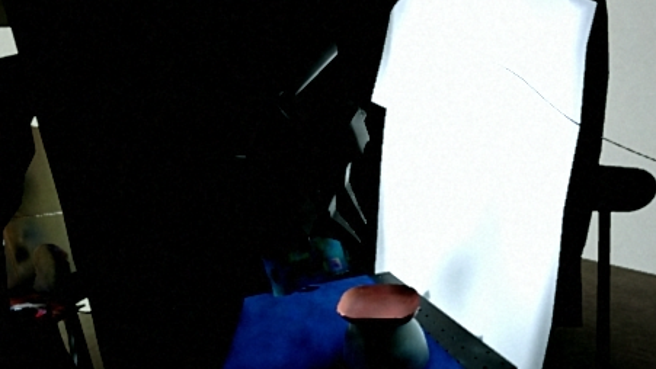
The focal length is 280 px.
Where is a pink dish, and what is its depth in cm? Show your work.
Pixel: (368, 301)
Opposite edges: (337, 305), (418, 305)
Span in pixels = 418 - 337 = 81 px
Actual span ~ 13.5 cm
Depth = focal length * actual span / span in pixels = 280 * 13.5 / 81 = 46.7 cm
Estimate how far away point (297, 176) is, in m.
0.264
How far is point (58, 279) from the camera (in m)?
1.110
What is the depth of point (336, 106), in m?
0.270
